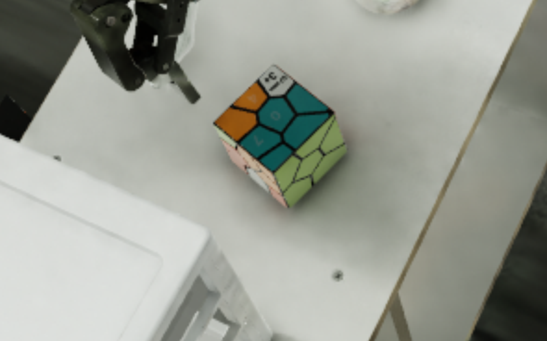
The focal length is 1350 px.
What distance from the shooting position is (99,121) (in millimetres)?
960

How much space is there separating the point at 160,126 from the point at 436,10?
8.28 inches

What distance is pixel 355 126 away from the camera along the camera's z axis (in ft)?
3.02

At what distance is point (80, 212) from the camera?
0.73 m

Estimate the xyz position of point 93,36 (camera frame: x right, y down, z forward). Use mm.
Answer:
(-97, -72, 721)

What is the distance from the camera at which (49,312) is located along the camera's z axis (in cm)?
71.3

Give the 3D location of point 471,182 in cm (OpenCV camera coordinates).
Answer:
(17.8, 1.1, 121.4)

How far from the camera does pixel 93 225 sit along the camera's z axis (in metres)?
0.73

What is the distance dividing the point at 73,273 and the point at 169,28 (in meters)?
0.14

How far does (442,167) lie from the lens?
894 millimetres

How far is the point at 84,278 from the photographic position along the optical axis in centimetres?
71.7

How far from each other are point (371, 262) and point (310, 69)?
153 millimetres

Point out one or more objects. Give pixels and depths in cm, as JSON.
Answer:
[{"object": "puzzle cube", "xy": [266, 143], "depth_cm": 86.1}]

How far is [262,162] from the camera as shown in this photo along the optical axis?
2.806 ft

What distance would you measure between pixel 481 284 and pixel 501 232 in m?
0.05
